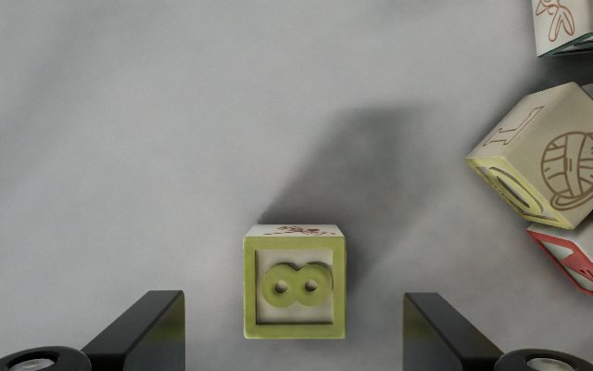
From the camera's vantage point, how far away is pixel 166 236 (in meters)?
0.17

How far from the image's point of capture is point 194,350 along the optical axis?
6.77 inches

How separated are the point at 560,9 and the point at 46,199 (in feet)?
0.59

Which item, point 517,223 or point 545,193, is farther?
point 517,223

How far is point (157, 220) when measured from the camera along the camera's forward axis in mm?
170

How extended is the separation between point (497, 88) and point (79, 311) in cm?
16.6

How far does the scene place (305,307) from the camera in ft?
0.46

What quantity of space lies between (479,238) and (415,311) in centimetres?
9.3

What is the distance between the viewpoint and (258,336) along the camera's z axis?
14.0 cm

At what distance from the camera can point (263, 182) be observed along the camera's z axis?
0.17 meters

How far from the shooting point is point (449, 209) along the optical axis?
0.558 ft

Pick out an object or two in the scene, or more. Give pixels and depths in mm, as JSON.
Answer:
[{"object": "alphabet cube", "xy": [559, 124], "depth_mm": 138}]

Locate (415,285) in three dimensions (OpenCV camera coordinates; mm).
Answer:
(42, 35, 171)

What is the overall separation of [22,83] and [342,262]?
126 mm

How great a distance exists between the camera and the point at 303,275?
14.0 cm

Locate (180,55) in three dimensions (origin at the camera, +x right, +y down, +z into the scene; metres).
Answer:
(-0.040, -0.045, 0.168)
